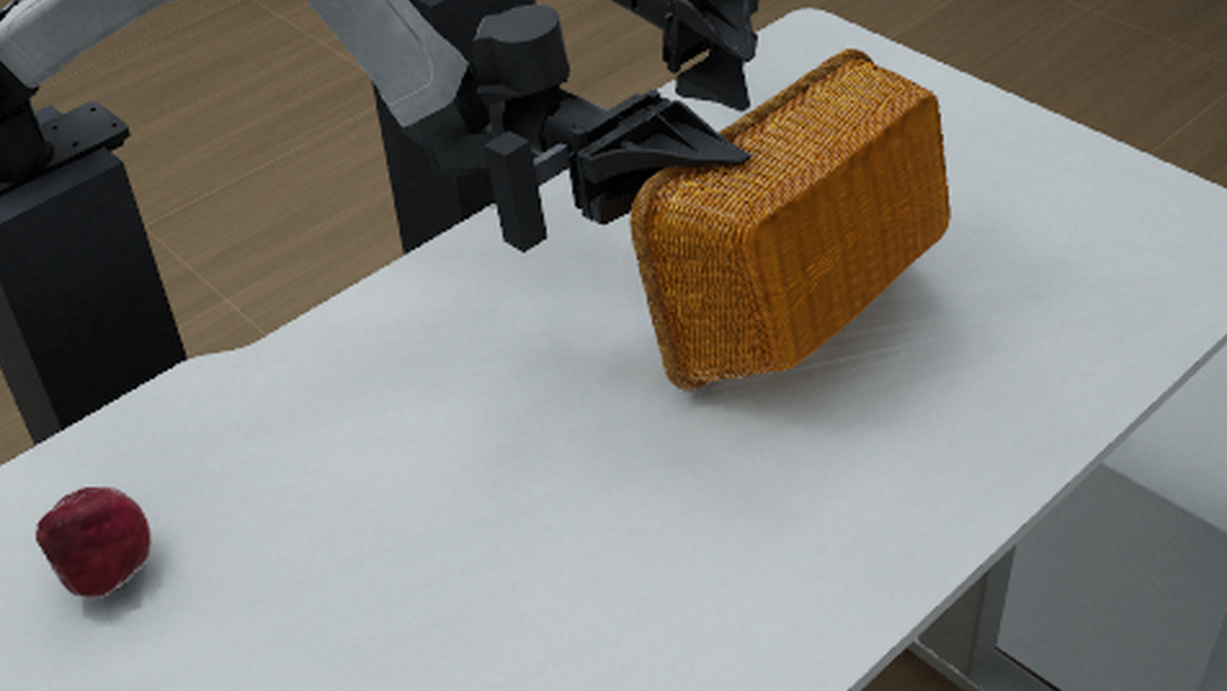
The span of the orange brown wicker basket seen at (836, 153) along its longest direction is 27.9 cm.
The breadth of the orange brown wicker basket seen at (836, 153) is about 18.0 cm.
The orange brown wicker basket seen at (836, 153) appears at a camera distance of 109.4 cm.
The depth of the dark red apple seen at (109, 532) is 103.2 cm.
